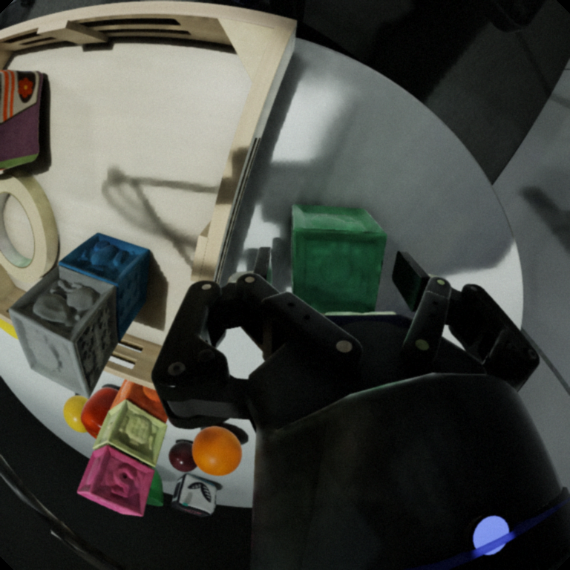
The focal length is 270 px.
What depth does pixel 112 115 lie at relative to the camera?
0.14 meters

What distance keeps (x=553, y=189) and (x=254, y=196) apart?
1.00 meters

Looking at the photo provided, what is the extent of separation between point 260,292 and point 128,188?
5.62 inches

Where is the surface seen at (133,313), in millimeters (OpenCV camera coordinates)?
(-123, 23, 196)

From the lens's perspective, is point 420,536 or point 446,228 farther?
point 446,228

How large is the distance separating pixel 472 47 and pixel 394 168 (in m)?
1.08

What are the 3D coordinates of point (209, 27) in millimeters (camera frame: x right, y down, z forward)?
(-40, -136, 94)

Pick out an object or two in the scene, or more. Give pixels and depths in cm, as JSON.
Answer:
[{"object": "pink block", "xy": [125, 474], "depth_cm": 17.1}, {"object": "grey block", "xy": [52, 332], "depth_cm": 10.1}, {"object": "orange fruit", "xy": [212, 441], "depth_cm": 28.9}, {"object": "blue block", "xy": [127, 262], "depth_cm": 17.6}]

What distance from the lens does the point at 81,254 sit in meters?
0.16

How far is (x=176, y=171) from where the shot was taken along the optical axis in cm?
16.4

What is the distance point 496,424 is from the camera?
31 mm

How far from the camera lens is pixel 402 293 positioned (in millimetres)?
149

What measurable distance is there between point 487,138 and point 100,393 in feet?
4.32

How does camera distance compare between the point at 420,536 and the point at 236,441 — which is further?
the point at 236,441

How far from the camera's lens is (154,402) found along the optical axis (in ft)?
0.82

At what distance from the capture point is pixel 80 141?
14.5cm

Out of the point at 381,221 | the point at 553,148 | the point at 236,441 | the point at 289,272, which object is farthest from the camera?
the point at 553,148

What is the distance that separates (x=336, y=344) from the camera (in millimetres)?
77
